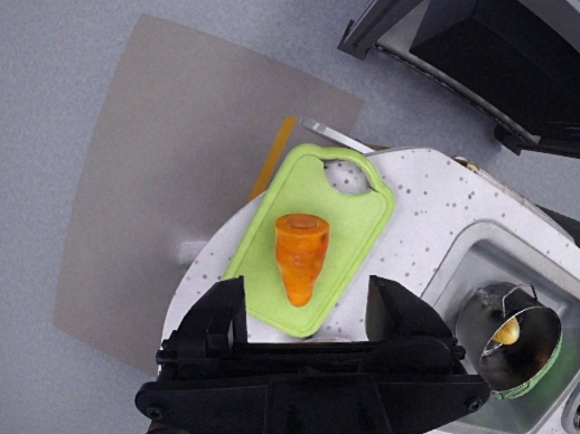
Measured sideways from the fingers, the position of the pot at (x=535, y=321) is 254 mm right.
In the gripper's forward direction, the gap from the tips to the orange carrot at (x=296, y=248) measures 51 mm.
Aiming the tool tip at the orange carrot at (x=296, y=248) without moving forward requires 3 mm left and 6 mm up.
